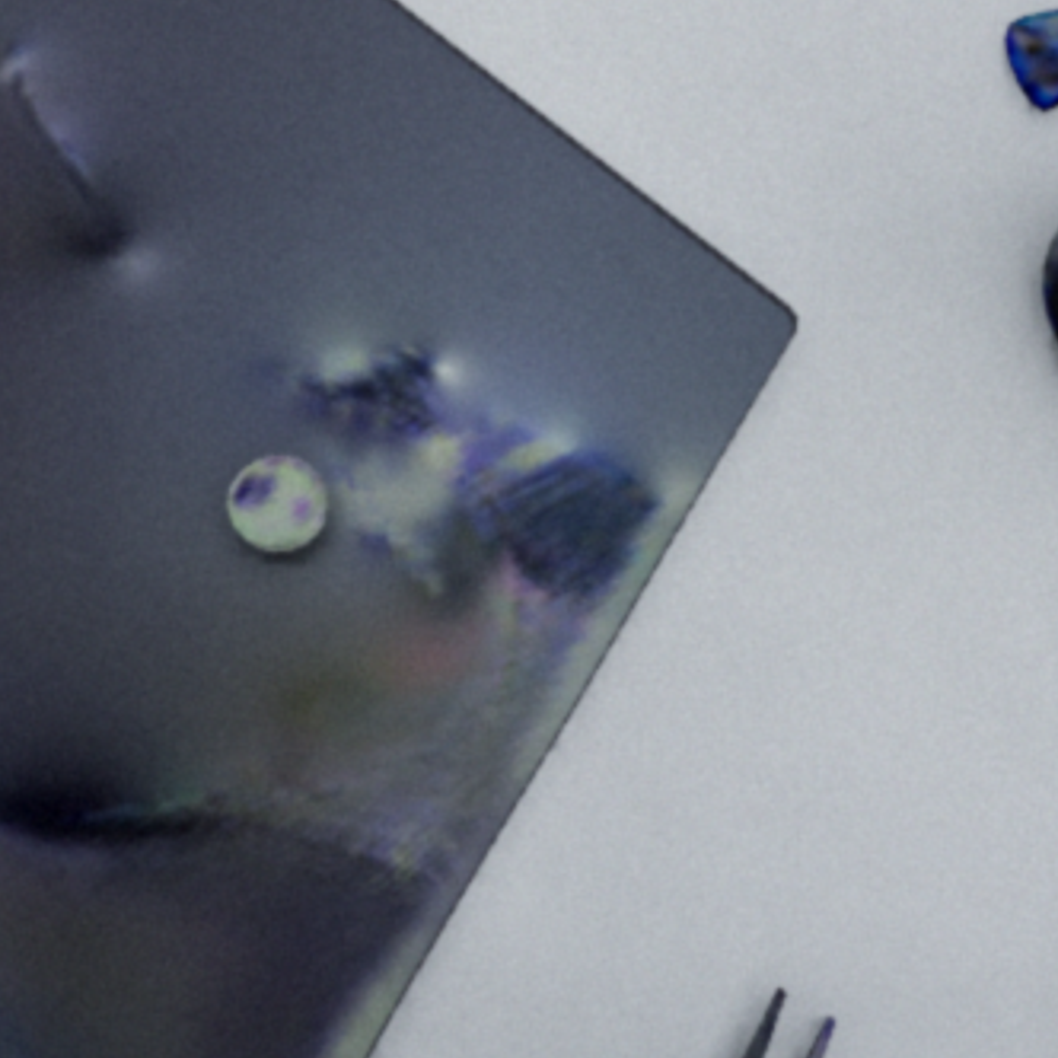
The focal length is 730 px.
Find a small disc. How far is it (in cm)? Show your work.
Location: (291, 501)
Endpoints: (230, 503), (327, 503)
Span in the image = 327 − 230 = 97 px
Physical span ≈ 2.0 cm
Distance = focal length × physical span ÷ span in the image = 730 × 2.0 ÷ 97 = 15.1 cm
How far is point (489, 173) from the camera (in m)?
0.178
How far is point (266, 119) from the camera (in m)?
0.180
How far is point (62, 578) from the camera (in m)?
0.152
